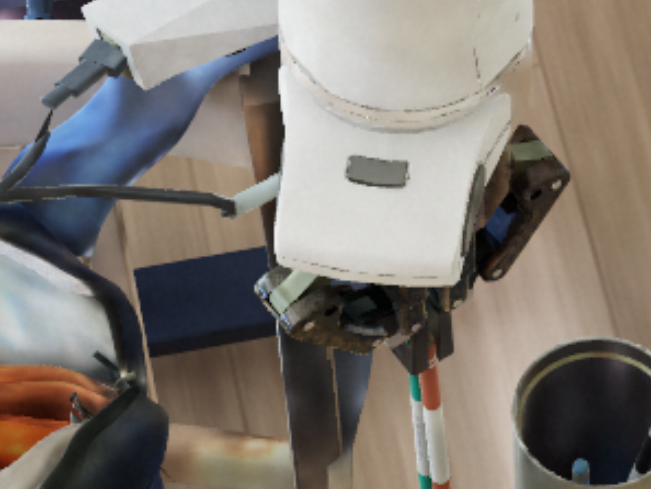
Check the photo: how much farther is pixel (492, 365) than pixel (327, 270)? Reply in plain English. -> Compared with pixel (327, 270), pixel (492, 365) is farther from the lens by 1.49 m.
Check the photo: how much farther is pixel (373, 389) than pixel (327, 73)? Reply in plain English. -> Compared with pixel (327, 73), pixel (373, 389) is farther from the lens by 1.49 m.
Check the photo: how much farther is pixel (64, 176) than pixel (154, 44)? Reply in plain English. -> Compared with pixel (154, 44), pixel (64, 176) is farther from the lens by 0.50 m.
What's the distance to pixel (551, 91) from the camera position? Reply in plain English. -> Pixel (551, 91) has a depth from the camera of 2.74 m.
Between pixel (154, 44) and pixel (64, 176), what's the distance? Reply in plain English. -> Pixel (154, 44) and pixel (64, 176) sit about 0.51 m from each other.
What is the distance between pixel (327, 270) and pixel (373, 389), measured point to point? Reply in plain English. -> The segment joining pixel (327, 270) and pixel (373, 389) has a length of 1.49 m.
